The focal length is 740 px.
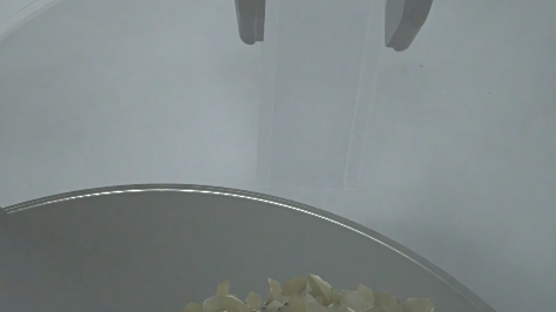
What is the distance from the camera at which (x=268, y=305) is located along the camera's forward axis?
10.4 centimetres

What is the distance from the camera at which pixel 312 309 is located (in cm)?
10.1

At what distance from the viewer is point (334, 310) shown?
0.333 ft

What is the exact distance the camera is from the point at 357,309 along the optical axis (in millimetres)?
102

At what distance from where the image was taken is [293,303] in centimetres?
10.1
